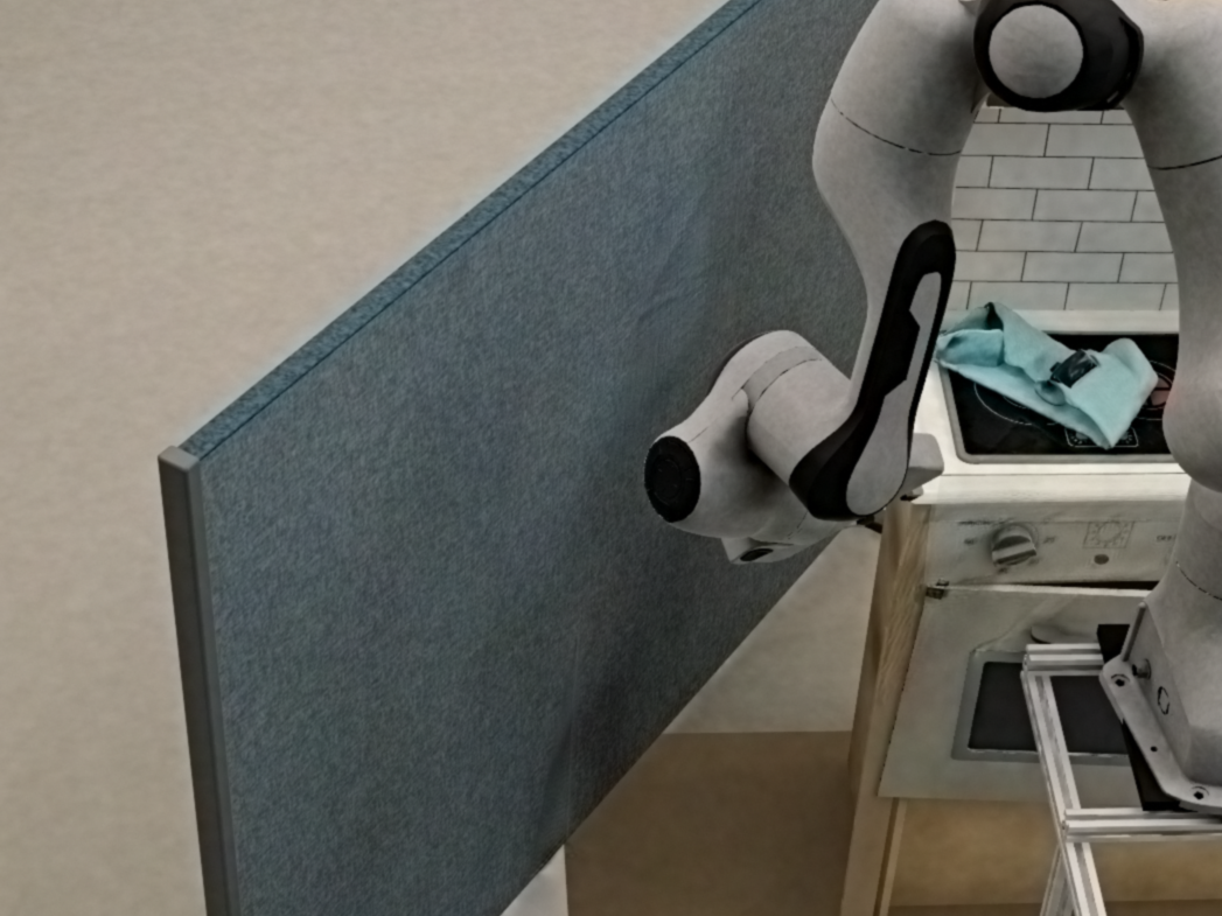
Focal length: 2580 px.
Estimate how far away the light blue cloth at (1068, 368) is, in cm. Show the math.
Actual span ≈ 19.9 cm
Edge pixels: (966, 317), (1141, 406)
Apparent span = √((1141 − 966)² + (406 − 317)²) = 196 px
Distance = focal length × actual span ÷ apparent span = 2580 × 19.9 ÷ 196 = 261.9 cm
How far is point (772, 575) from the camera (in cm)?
317.3
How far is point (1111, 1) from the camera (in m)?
1.824
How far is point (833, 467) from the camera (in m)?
2.009
